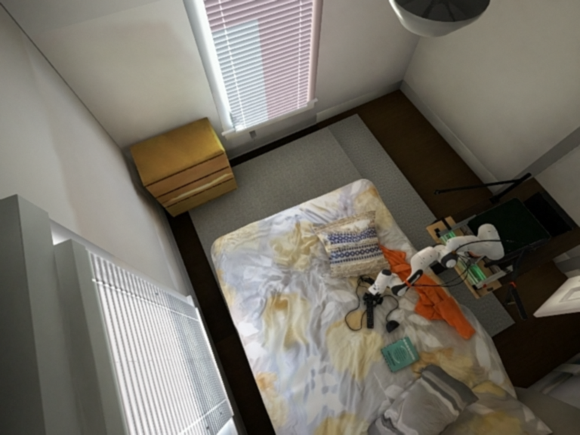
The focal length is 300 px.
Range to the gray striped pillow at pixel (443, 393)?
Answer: 6.3 feet.
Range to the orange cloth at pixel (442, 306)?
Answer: 7.4 feet.
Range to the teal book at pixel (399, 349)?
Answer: 7.2 feet.
